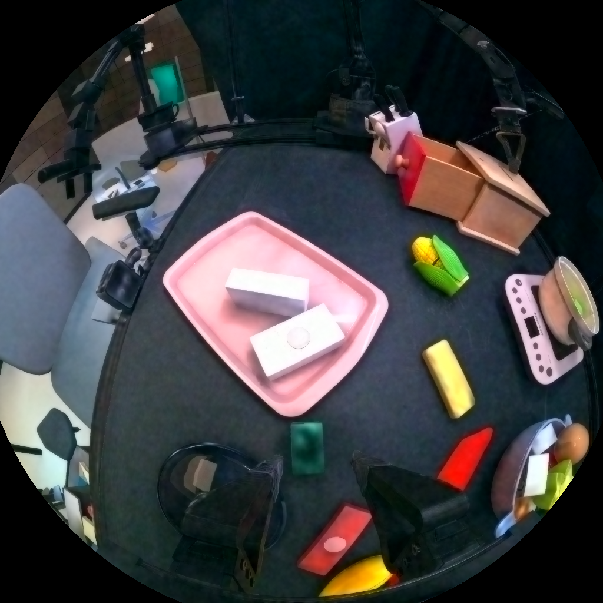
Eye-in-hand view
**dist the wooden box at (483, 209) to the round pot at (548, 291) (cm)? Round it.**
15

**Range to the round pot at (548, 291) (cm)? Round it.**
16

**Can you tell if the wooden box at (483, 209) is closer to the camera than pixel (446, 261)?**
no

**Which is at less depth: the white rectangular block at (284, 292) or pixel (401, 98)?**
white rectangular block at (284, 292)

**How far from the camera would you say the toy corn cob at (448, 257) is (cm)? Round it.**
20

**camera distance: pixel (331, 527) less than pixel (547, 283)?**
yes

**What's the range from the camera to pixel (387, 390) (cm)? Round it.**
18

**the depth at pixel (200, 266) (cm)? Round it.**
24

